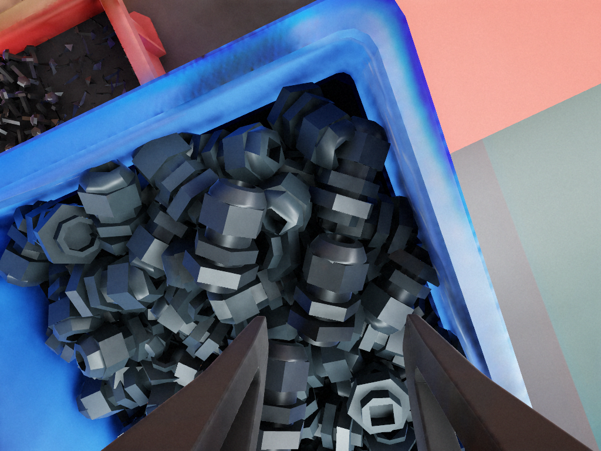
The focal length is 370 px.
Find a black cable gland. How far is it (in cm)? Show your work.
Pixel: (333, 272)
Opposite edges: (315, 345), (342, 234)
Size in pixels = sqrt((342 - 315)^2 + (345 - 234)^2) = 114 px
Actual size ≈ 3.6 cm
Distance from the camera = focal length * actual size / size in pixels = 370 * 3.6 / 114 = 11.7 cm
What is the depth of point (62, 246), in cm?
12.5
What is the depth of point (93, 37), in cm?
20.8
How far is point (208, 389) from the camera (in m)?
0.072
